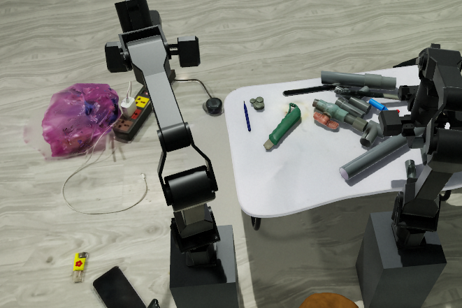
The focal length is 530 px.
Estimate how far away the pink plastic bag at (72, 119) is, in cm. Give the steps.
Real size ≈ 24.1 cm
Edges: (41, 126), (120, 109)
Size in the image = √((120 − 41)² + (126 − 109)²) = 81 px
Depth = focal length × real size ÷ size in the image = 530 × 24.1 ÷ 81 = 157.7 cm
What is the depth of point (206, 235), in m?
1.108
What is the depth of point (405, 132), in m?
1.183
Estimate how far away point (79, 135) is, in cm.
162.7
